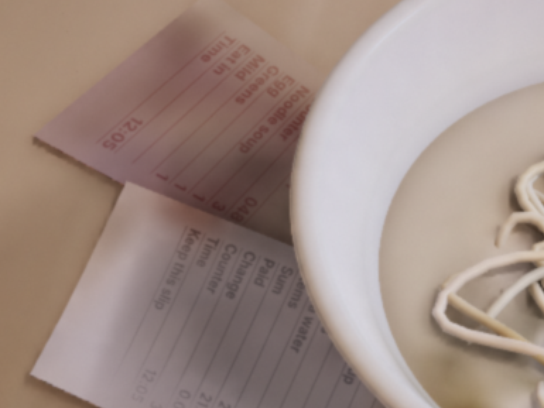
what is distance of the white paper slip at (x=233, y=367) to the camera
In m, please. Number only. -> 0.78
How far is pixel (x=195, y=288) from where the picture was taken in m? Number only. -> 0.80
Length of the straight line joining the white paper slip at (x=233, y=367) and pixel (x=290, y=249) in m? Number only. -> 0.05
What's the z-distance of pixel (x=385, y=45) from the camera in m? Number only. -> 0.74
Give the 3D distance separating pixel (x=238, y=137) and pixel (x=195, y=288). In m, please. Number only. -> 0.06
